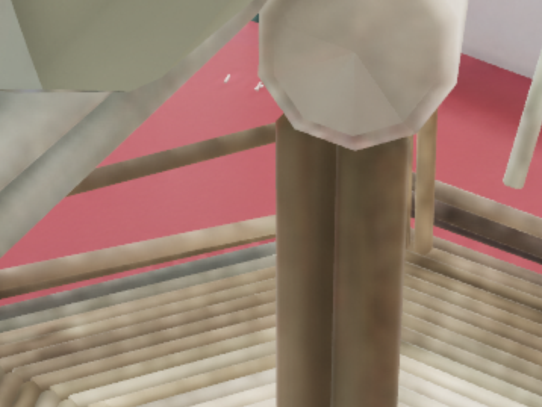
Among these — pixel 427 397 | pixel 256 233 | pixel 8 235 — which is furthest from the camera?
pixel 256 233

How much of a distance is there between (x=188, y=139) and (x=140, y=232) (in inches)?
2.83

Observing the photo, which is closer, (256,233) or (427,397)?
(427,397)

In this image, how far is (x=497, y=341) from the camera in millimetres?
289

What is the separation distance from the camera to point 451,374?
0.919 feet

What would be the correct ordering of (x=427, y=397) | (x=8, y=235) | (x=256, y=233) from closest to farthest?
1. (x=8, y=235)
2. (x=427, y=397)
3. (x=256, y=233)

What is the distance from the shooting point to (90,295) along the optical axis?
30.8 centimetres

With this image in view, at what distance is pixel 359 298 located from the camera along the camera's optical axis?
8.5cm

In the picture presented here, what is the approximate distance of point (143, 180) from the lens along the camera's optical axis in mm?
486

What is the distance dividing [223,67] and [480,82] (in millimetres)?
112

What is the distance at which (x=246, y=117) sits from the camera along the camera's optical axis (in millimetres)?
533

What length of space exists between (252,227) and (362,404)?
0.736 feet

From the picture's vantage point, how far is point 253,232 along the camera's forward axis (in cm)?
31.3

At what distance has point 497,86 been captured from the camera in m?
0.559

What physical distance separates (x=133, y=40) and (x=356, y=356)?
6.9 centimetres

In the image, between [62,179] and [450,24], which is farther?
[62,179]

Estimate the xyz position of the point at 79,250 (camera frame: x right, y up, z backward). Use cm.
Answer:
(-6.3, -1.6, -44.4)

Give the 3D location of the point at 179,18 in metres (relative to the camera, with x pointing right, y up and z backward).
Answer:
(-0.001, 0.003, -0.020)

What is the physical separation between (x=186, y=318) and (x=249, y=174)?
0.641ft

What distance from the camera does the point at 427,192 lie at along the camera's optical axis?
0.310m

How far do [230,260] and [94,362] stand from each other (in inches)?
1.95

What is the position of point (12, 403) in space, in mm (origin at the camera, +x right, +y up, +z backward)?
(-53, -41, -274)
